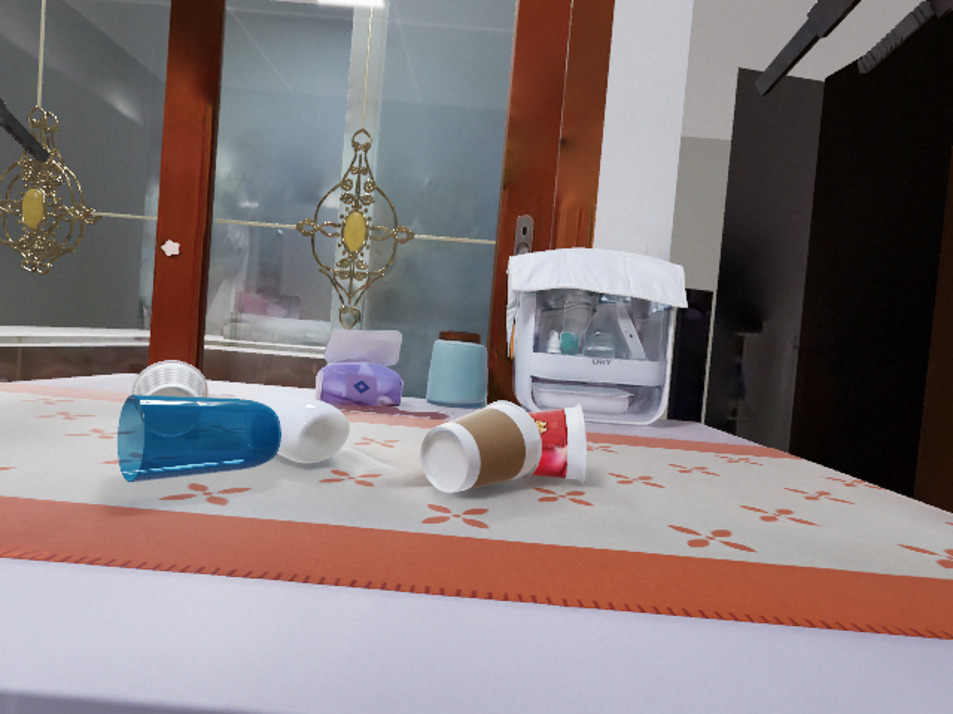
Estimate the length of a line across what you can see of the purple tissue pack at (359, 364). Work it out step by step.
Actual size: about 12.8 cm
Endpoints: (358, 405), (360, 330)
Size in the image = sqrt((360 - 358)^2 + (405 - 330)^2) = 75 px
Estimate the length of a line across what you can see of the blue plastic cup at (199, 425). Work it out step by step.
Actual size: about 5.9 cm
Endpoints: (199, 397), (199, 474)
Size in the image = 474 - 397 = 77 px
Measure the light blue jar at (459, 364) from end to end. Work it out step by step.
Actual size: about 14.0 cm
Endpoints: (455, 407), (463, 331)
Size in the image = sqrt((463 - 455)^2 + (407 - 331)^2) = 76 px
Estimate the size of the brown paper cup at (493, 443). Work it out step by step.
Actual size: about 10.6 cm
Endpoints: (420, 457), (540, 435)
Size in the image = sqrt((540 - 420)^2 + (457 - 435)^2) = 122 px
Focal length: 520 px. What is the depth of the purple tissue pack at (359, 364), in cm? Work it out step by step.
Distance from the camera = focal length * actual size / size in the image = 520 * 12.8 / 75 = 88.7 cm
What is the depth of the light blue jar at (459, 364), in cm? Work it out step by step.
Distance from the camera = focal length * actual size / size in the image = 520 * 14.0 / 76 = 95.8 cm
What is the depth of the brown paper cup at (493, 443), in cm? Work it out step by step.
Distance from the camera = focal length * actual size / size in the image = 520 * 10.6 / 122 = 45.2 cm
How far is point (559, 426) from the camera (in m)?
0.476
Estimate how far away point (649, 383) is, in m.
0.894
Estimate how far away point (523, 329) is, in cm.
91.8
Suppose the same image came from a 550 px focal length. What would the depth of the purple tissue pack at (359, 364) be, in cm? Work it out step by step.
Distance from the camera = focal length * actual size / size in the image = 550 * 12.8 / 75 = 93.9 cm
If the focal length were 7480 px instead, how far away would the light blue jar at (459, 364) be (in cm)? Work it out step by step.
Distance from the camera = focal length * actual size / size in the image = 7480 * 14.0 / 76 = 1377.9 cm
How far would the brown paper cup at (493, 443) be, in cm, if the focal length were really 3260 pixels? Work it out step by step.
Distance from the camera = focal length * actual size / size in the image = 3260 * 10.6 / 122 = 283.2 cm
